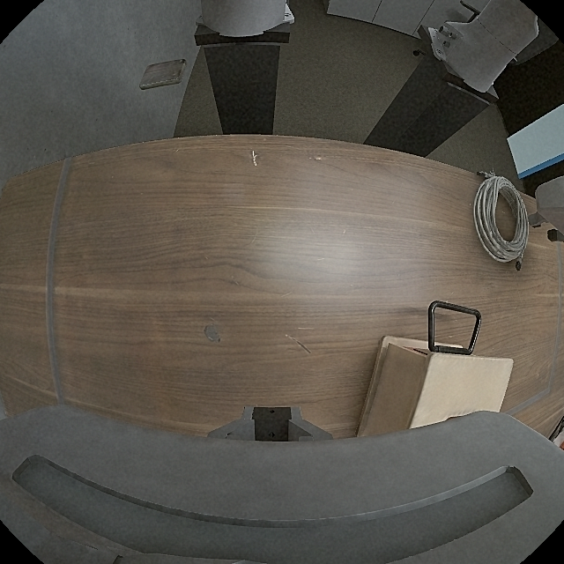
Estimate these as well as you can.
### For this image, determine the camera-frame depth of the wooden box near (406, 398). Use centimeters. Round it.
Around 23 centimeters.

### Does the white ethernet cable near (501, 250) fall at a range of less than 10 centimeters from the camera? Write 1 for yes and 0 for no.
0

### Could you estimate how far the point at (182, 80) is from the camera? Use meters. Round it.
Roughly 1.09 meters from the viewpoint.

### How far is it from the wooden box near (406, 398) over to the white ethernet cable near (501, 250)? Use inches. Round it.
Around 12 inches, point to point.

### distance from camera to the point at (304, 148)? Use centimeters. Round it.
31 centimeters or so.

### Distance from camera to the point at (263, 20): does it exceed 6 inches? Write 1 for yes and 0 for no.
1

